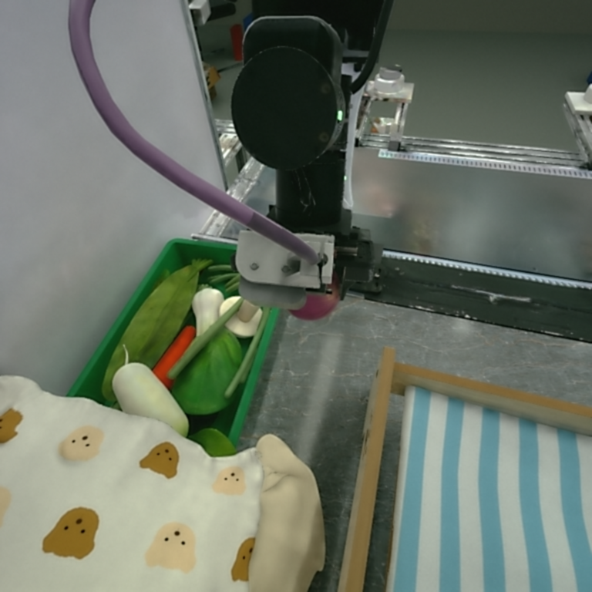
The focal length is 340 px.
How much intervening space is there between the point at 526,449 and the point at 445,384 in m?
0.104

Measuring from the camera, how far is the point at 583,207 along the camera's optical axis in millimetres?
736

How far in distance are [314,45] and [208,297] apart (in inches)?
17.60

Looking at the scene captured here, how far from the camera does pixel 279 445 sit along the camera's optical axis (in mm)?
388

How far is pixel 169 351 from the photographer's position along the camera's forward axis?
20.78 inches

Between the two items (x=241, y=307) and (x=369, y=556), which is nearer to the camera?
(x=369, y=556)

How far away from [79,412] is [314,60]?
1.260 ft

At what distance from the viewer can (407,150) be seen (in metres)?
0.917

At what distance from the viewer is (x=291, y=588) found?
336 mm

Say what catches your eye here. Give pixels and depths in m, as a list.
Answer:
- green beans (206,334): 0.499 m
- long green leafy vegetable (174,298): 0.562 m

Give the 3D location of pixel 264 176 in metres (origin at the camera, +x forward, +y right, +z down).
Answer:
(0.872, -0.081, -0.305)

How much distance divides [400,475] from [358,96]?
1.479 ft

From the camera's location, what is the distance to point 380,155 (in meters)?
0.909

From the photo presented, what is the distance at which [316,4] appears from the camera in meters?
0.210

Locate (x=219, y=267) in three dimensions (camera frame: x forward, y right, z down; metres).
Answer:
(0.643, -0.144, -0.054)

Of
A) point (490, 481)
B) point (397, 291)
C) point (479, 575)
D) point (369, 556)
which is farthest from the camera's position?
point (397, 291)

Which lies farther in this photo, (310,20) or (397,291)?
(397,291)

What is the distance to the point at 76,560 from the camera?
10.38 inches
